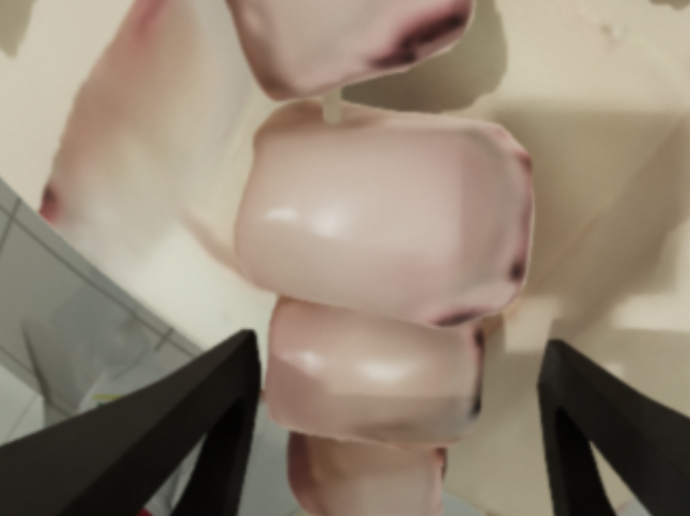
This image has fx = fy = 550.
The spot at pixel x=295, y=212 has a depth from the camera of 8.8 centimeters.
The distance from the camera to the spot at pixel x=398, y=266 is 8.6 centimeters.
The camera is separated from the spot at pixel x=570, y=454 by 9.7 centimeters.
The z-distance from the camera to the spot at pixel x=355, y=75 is 7.7 centimeters.
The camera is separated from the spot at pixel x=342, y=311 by 10.9 centimeters.
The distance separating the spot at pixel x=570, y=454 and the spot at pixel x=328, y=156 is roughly 7.2 centimeters.
